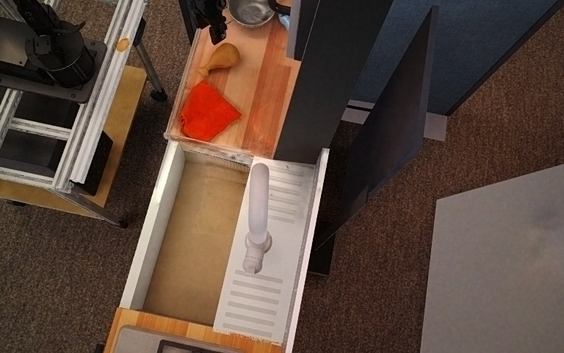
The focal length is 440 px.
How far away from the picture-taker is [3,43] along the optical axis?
0.803 metres

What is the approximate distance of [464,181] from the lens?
1.400 metres

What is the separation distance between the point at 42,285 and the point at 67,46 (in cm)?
78.6

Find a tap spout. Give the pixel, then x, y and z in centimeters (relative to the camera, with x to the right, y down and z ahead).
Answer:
[261,218], at (-2.8, 5.7, 58.8)

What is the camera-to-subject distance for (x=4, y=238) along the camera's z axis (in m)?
1.285

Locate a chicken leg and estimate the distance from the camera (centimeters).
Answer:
(221, 57), 85.4 centimeters

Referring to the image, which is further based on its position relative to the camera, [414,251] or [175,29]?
[175,29]

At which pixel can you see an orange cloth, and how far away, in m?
(211,112), 0.842 m

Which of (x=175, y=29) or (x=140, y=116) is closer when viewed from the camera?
(x=140, y=116)

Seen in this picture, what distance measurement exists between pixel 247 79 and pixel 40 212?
33.10 inches

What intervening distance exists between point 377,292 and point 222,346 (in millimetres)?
683

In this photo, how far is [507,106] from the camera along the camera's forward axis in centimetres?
148.0

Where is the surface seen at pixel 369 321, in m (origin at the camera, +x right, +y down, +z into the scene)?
(0.252, 0.418, 1.270)

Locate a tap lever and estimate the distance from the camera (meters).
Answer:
(252,266), 0.718 meters

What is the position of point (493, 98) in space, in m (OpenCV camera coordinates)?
(0.718, -0.262, 1.485)

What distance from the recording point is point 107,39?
0.882 metres

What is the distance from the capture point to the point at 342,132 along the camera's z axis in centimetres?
142.6

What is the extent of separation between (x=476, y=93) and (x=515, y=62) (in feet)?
0.629

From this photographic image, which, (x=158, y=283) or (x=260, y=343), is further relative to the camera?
(x=158, y=283)

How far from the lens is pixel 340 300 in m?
1.282

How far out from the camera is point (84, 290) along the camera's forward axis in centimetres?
125.6
